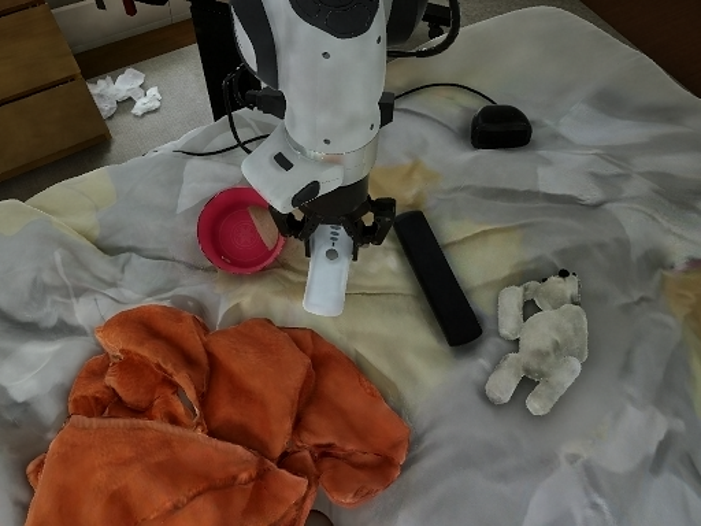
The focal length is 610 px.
Operator: distance from camera to the orange towel at (x=338, y=412)? Answer in a sentence.
Robot: The orange towel at (x=338, y=412) lies at roughly 74.5 centimetres from the camera.
Operator: distance from camera to the pinkish-red bowl at (x=230, y=211)? Answer in a sentence.
Robot: The pinkish-red bowl at (x=230, y=211) lies at roughly 86.8 centimetres from the camera.
Operator: distance from camera to the spot at pixel (x=233, y=254)? Answer in a sentence.
Robot: The spot at pixel (x=233, y=254) lies at roughly 86.3 centimetres from the camera.
